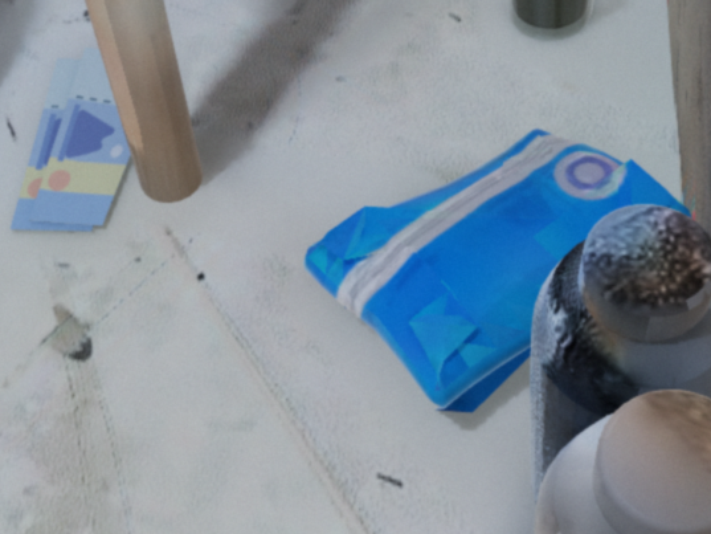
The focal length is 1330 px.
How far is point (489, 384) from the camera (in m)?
0.730
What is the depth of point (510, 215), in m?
0.715
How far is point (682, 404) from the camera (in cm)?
44.0
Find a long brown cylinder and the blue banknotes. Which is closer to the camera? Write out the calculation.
Long brown cylinder: at (133, 35), depth ≈ 67.8 cm
Blue banknotes: at (19, 223), depth ≈ 79.5 cm
Comparison: 67.8 < 79.5
Closer: long brown cylinder
